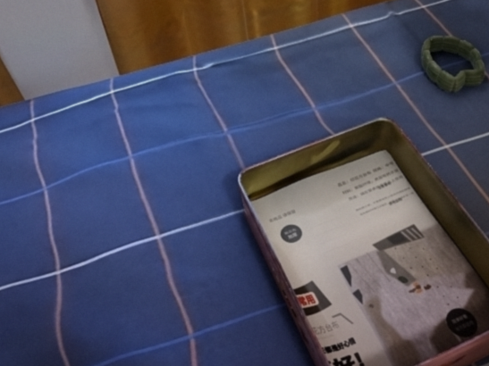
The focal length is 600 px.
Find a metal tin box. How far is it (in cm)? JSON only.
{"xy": [308, 156], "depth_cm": 54.4}
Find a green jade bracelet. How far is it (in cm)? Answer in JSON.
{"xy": [458, 81], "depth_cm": 61.4}
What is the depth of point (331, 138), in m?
0.54
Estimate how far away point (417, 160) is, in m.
0.52
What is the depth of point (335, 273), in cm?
49.5
